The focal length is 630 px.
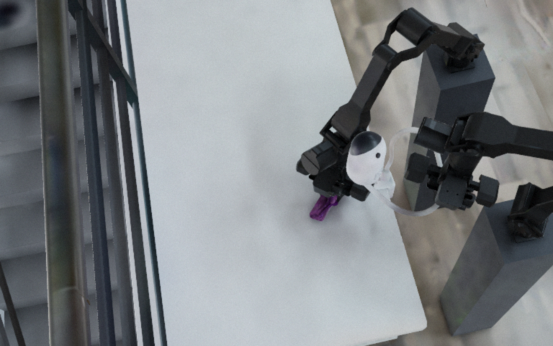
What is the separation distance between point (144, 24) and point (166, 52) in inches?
5.17

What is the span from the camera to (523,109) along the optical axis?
248.3 centimetres

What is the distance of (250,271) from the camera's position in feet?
5.04

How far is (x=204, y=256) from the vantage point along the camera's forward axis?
61.70 inches

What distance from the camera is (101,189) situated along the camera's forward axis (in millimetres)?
1672

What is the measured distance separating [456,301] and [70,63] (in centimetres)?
132.6

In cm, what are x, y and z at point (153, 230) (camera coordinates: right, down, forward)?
(-43.0, 19.9, 218.8)

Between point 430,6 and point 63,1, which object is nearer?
point 63,1

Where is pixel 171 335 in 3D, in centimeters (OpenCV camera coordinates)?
(-24.9, 38.6, 149.5)

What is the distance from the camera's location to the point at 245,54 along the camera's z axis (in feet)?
5.93

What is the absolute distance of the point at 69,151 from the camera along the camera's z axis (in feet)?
4.77

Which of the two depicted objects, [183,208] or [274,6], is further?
[274,6]

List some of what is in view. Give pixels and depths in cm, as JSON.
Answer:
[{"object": "purple cloth", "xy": [326, 205], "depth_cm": 154.9}, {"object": "dark metal railing", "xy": [66, 312], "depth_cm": 128.8}]

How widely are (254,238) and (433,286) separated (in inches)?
36.87

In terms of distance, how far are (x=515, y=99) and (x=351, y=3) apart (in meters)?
0.83

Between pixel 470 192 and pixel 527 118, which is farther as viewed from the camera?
pixel 527 118

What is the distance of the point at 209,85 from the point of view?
1.78m

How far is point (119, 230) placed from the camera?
1808 millimetres
